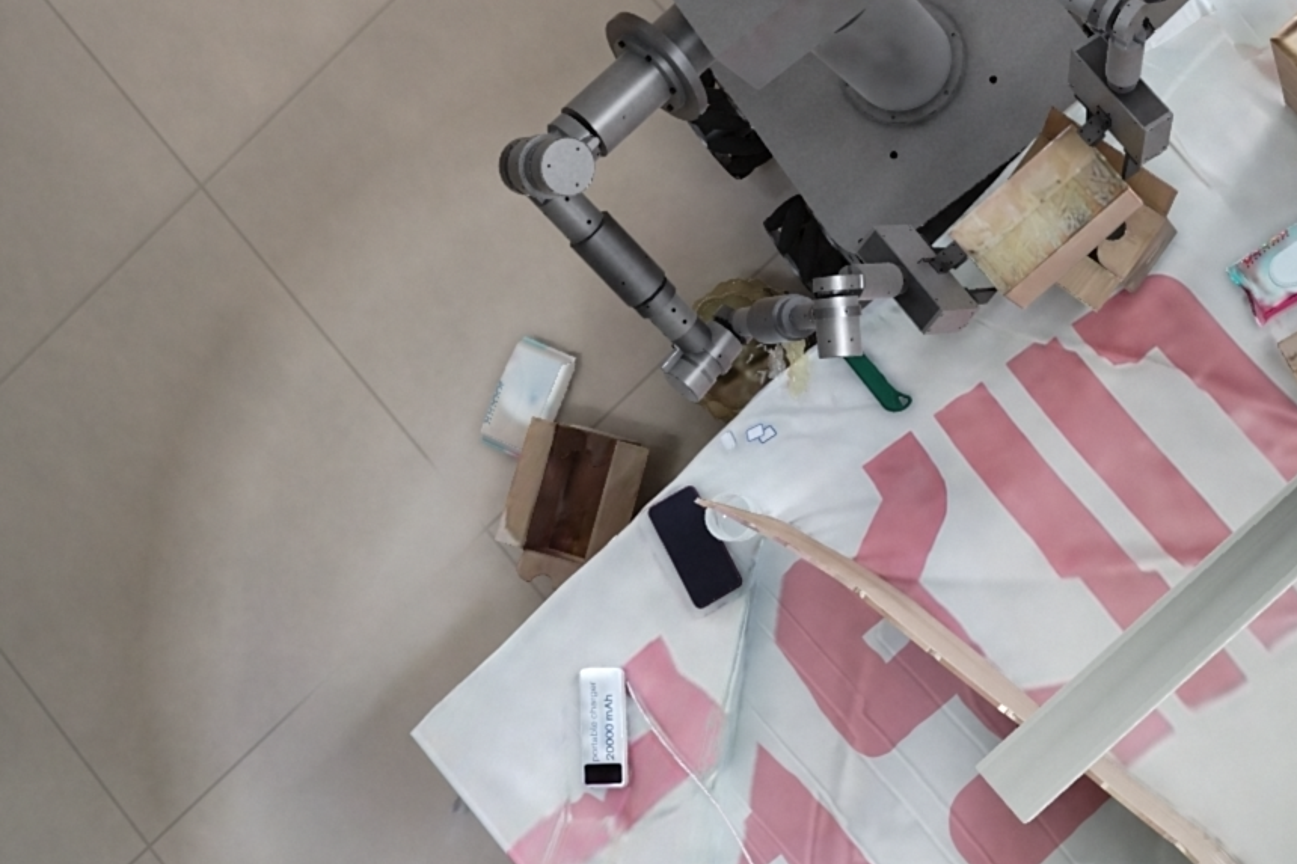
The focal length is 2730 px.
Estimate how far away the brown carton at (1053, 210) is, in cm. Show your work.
True size ≈ 21.2 cm
Edge pixels: (983, 273), (1109, 162)
Size in pixels = √((1109 − 983)² + (273 − 162)²) = 168 px
Depth = focal length × true size / size in pixels = 2730 × 21.2 / 168 = 344.5 cm
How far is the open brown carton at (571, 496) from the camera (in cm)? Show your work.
True size ≈ 24.3 cm
Edge pixels: (548, 575), (592, 429)
Size in pixels = √((592 − 548)² + (575 − 429)²) = 152 px
Depth = focal length × true size / size in pixels = 2730 × 24.3 / 152 = 436.4 cm
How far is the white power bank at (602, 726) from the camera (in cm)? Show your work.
True size ≈ 16.8 cm
Edge pixels: (601, 668), (605, 786)
Size in pixels = √((605 − 601)² + (786 − 668)²) = 118 px
Depth = focal length × true size / size in pixels = 2730 × 16.8 / 118 = 388.7 cm
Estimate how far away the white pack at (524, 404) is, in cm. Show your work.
True size ≈ 18.9 cm
Edge pixels: (504, 452), (549, 346)
Size in pixels = √((549 − 504)² + (452 − 346)²) = 115 px
Depth = focal length × true size / size in pixels = 2730 × 18.9 / 115 = 448.7 cm
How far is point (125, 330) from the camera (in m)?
4.746
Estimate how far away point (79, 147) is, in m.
4.808
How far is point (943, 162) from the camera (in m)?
4.113
